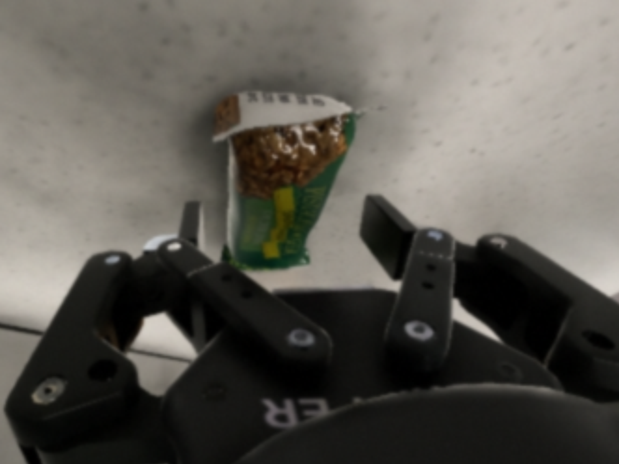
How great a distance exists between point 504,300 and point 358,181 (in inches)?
3.12

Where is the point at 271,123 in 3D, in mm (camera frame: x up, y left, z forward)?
(33, 13, 112)

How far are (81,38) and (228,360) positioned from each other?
94mm

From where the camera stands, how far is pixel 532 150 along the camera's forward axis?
0.621 feet

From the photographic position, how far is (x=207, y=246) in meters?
0.22

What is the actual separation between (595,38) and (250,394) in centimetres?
15.0

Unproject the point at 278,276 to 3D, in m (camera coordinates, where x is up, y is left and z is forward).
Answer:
(-0.037, 0.028, 0.295)

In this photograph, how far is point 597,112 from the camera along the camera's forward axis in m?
0.17

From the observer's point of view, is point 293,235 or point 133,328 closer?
point 133,328

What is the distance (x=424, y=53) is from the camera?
0.407 feet

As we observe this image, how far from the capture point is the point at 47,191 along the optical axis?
0.14m

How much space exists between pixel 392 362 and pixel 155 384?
1.775 ft

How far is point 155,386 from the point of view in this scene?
20.31 inches

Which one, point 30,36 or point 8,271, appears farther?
point 8,271

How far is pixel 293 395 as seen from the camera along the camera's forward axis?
0.236ft

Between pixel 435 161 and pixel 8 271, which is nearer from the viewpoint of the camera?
pixel 435 161

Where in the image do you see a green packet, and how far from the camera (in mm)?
(276, 164), 124 mm

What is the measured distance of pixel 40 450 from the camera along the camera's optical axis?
0.06m
